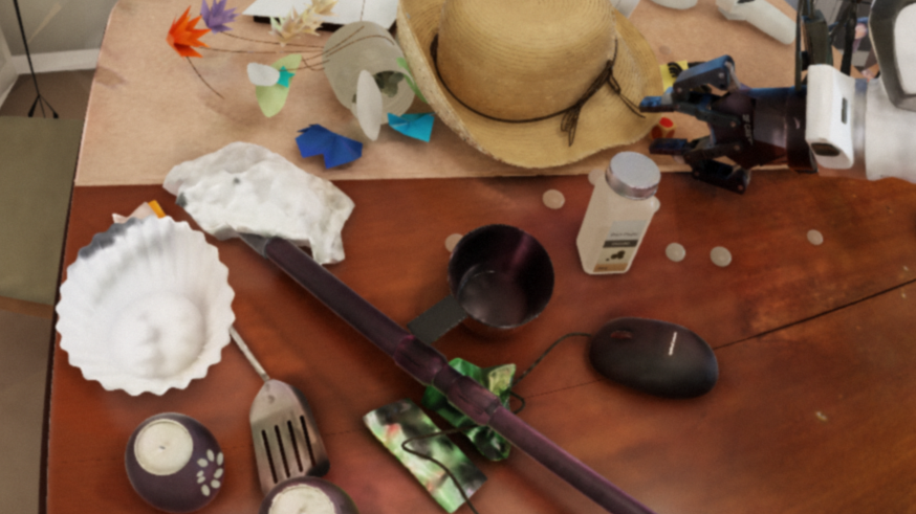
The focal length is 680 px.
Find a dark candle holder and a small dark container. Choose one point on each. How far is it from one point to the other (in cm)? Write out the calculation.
Dark candle holder: pixel (308, 510), depth ≈ 36.7 cm
Small dark container: pixel (510, 282), depth ≈ 55.8 cm
Offset across the image ≈ 18.5 cm
Depth offset = 55.8 - 36.7 = 19.1 cm
Distance = √(offset across the image² + depth offset²) = √(18.5² + 19.1²) = 26.6 cm
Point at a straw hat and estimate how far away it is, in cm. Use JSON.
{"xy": [582, 85], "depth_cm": 64.6}
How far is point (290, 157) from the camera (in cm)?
66.8
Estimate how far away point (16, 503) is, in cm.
110.5
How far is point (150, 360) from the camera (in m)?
0.497
